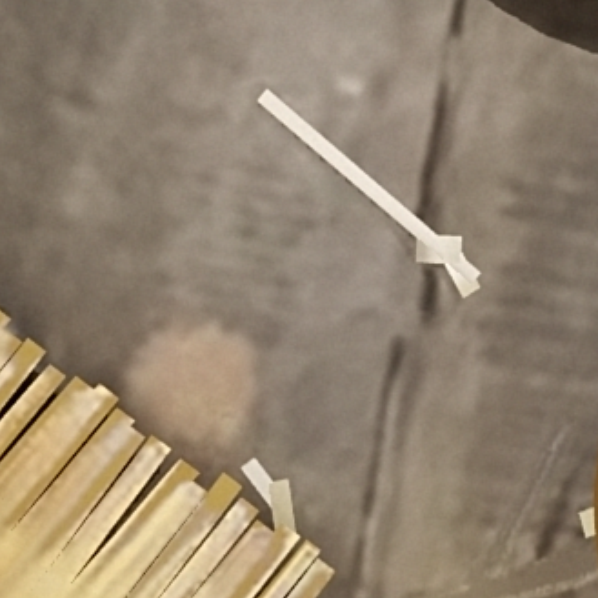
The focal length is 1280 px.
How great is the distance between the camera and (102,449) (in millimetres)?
269

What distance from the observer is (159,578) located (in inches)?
10.89

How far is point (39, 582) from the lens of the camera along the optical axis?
0.272m

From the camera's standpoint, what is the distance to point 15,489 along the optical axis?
267 mm

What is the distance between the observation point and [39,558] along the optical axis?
0.889 ft

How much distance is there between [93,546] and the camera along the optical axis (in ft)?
0.895

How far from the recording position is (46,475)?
26.8 centimetres
